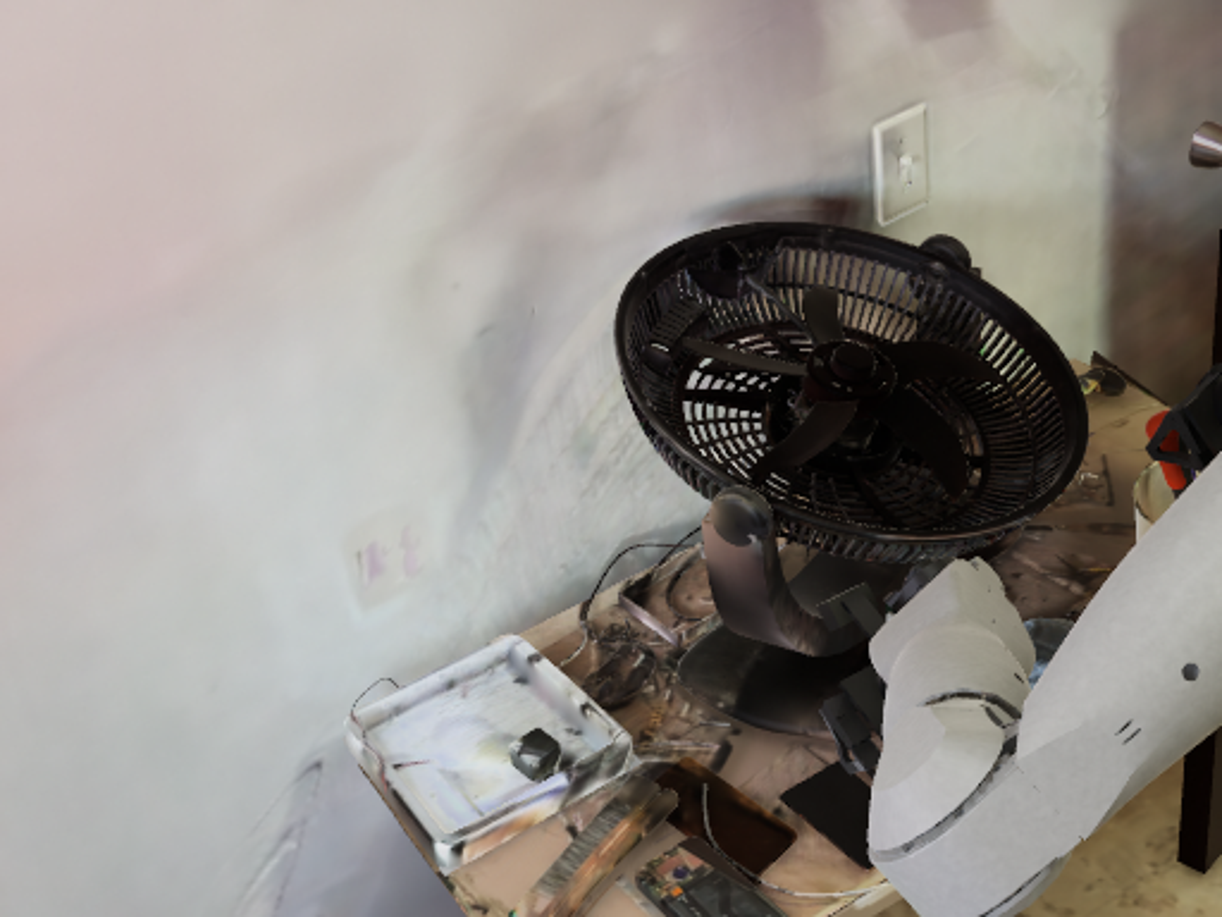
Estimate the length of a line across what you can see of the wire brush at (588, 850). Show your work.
Physical size ≈ 4.5 cm
Opposite edges: (575, 838), (610, 871)
Size in pixels = sqrt((610 - 575)^2 + (871 - 838)^2) = 48 px
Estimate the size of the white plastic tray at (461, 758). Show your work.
Physical size ≈ 21.8 cm
Opposite edges: (384, 796), (577, 686)
Size in pixels = sqrt((577 - 384)^2 + (796 - 686)^2) = 222 px
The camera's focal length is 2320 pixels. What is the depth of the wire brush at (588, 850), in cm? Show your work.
Distance = focal length * physical size / size in pixels = 2320 * 4.5 / 48 = 217.5 cm
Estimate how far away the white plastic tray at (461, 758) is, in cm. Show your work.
Distance = focal length * physical size / size in pixels = 2320 * 21.8 / 222 = 227.8 cm
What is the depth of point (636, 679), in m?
2.280
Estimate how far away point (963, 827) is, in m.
1.348
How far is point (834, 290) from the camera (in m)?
2.344
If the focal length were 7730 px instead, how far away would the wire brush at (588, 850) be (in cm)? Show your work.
Distance = focal length * physical size / size in pixels = 7730 * 4.5 / 48 = 724.7 cm
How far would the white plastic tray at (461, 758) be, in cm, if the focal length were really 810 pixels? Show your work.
Distance = focal length * physical size / size in pixels = 810 * 21.8 / 222 = 79.5 cm
